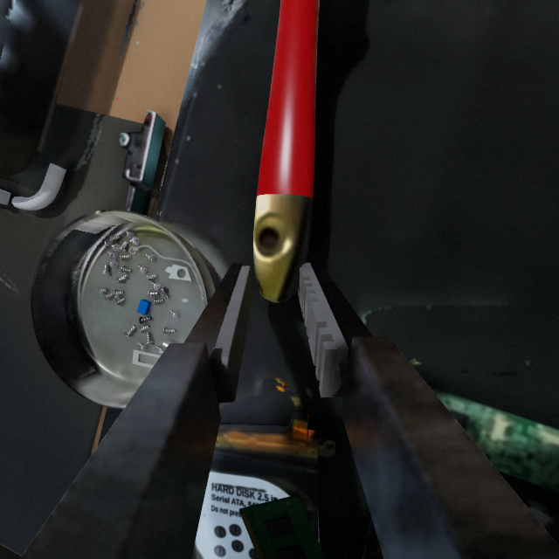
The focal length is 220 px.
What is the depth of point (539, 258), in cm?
9.0
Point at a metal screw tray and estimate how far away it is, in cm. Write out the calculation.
Location: (77, 252)
Edge pixels: (50, 365), (171, 230)
Size in the image = sqrt((171 - 50)**2 + (365 - 230)**2) = 181 px
Real size ~ 8.8 cm
Depth = focal length * real size / size in the image = 220 * 8.8 / 181 = 10.7 cm
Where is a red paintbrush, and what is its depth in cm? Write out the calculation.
Location: (285, 181)
Edge pixels: (262, 149), (314, 152)
Size in the image = sqrt((314 - 262)**2 + (152 - 149)**2) = 52 px
Real size ~ 1.7 cm
Depth = focal length * real size / size in the image = 220 * 1.7 / 52 = 7.2 cm
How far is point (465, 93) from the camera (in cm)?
9.1
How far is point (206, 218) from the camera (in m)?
0.110
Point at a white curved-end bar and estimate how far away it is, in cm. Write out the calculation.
Location: (38, 202)
Edge pixels: (22, 209), (65, 169)
Size in the image = sqrt((65 - 22)**2 + (209 - 169)**2) = 59 px
Real size ~ 3.1 cm
Depth = focal length * real size / size in the image = 220 * 3.1 / 59 = 11.6 cm
